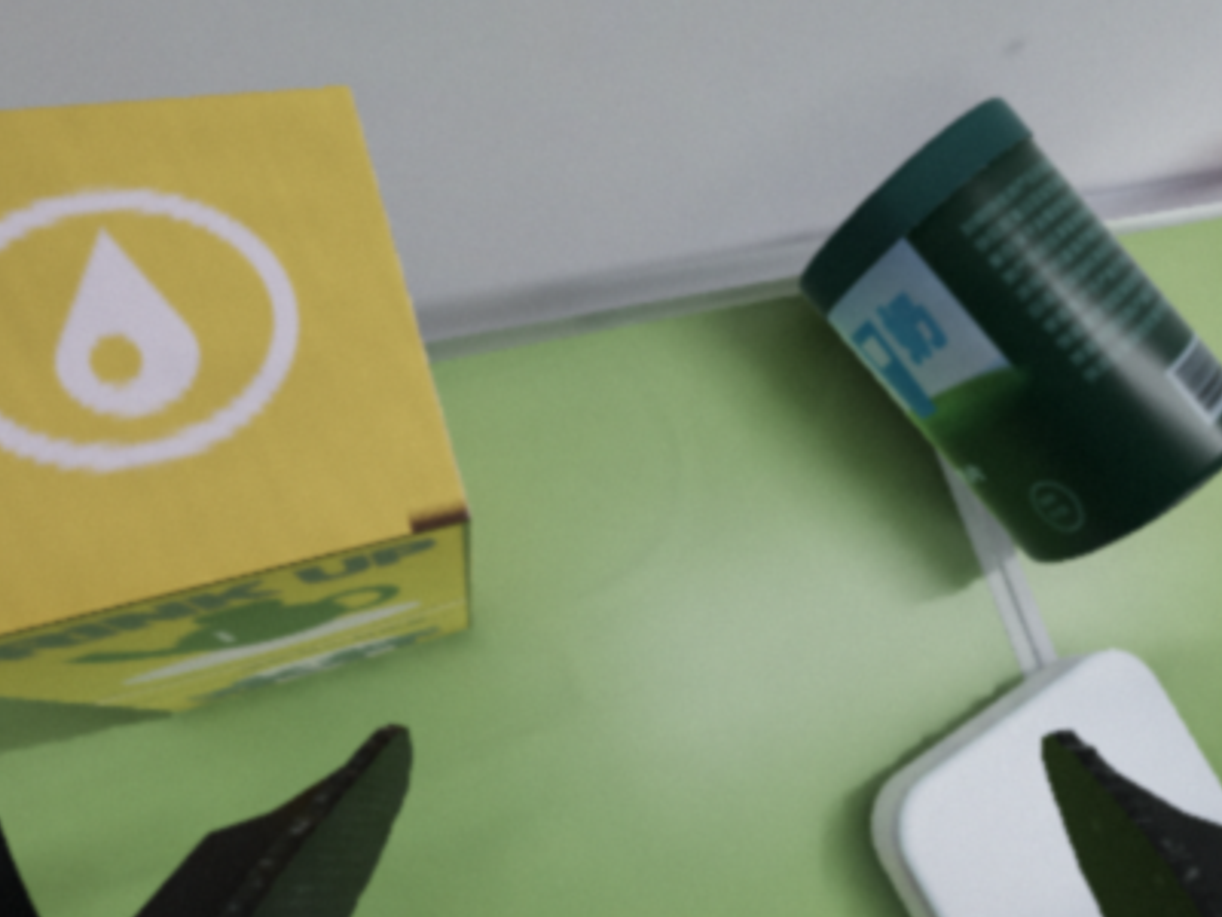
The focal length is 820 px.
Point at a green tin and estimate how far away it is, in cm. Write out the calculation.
Position in the image: (1113, 405)
Edge pixels: (922, 220), (1166, 510)
Apparent size = sqrt((1166 - 922)^2 + (510 - 220)^2) = 379 px
Actual size ≈ 13.4 cm
Depth = focal length * actual size / apparent size = 820 * 13.4 / 379 = 29.0 cm
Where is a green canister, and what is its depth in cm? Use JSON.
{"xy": [936, 169], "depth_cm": 28.5}
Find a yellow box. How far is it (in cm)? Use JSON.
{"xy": [47, 414], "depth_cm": 13.7}
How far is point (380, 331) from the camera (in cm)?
15.5
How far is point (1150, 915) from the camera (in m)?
0.097
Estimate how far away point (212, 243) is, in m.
0.151
